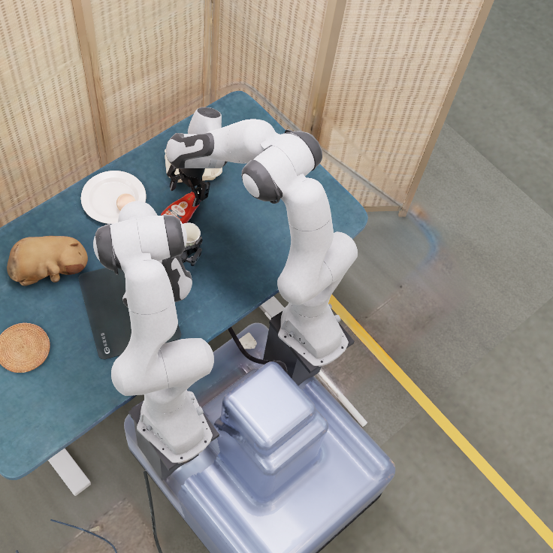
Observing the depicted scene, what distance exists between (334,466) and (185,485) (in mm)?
485

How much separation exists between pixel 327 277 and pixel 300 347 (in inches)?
14.12

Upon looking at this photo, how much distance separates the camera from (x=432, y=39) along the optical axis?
279.2 centimetres

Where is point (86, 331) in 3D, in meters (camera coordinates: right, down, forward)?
(-0.563, 0.164, 2.542)

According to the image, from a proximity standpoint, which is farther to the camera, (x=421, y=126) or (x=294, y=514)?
(x=421, y=126)

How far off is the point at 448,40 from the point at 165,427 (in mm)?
1543

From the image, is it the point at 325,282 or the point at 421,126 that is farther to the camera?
the point at 421,126

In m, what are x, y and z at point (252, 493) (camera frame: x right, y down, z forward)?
(-0.074, 0.680, 2.686)

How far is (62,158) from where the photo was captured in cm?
311.5

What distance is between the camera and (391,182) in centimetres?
350.7

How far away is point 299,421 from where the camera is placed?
2445mm

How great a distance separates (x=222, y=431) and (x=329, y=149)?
1242 mm

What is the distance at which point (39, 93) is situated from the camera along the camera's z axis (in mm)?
2777

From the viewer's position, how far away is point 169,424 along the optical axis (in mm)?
2313

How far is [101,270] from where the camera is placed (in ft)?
8.664

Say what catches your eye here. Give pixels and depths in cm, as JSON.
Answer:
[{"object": "brown capybara plush", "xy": [45, 258], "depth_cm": 253.6}, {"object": "brown rattan coaster", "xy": [32, 349], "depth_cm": 249.2}]

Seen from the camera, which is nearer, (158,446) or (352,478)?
(158,446)

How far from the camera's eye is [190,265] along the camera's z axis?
105.51 inches
